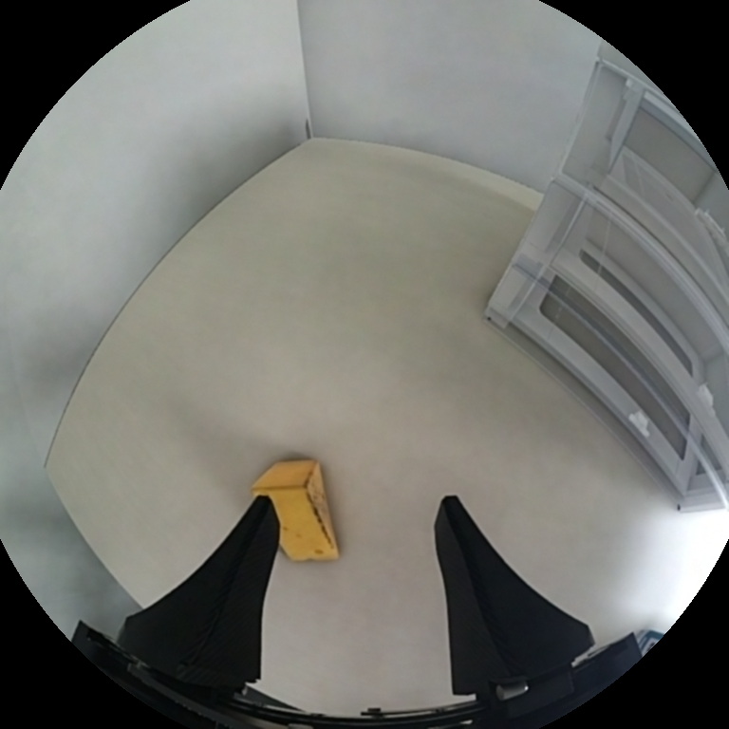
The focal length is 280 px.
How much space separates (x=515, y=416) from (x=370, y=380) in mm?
118

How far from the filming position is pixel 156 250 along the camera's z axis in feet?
0.87

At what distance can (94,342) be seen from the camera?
22.3 cm

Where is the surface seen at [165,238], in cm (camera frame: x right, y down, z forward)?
(-25.7, -16.2, 27.0)

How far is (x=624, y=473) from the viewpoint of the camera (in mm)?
163

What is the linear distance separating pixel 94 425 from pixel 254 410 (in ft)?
0.67

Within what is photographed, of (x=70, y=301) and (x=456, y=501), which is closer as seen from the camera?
(x=456, y=501)

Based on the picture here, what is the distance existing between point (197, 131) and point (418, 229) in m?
0.31

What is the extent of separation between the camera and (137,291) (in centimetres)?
25.8

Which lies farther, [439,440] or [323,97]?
[323,97]

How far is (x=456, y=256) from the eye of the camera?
0.850 feet

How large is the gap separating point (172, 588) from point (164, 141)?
44.9 centimetres

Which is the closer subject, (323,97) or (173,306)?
(173,306)

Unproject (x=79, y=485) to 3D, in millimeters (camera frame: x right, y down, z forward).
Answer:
(-301, 128, 162)

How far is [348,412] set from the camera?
0.20 m

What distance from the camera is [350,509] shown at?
16.9 cm

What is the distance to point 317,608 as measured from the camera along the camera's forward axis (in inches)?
5.44

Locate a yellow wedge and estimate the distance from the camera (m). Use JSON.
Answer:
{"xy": [304, 480], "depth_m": 0.141}
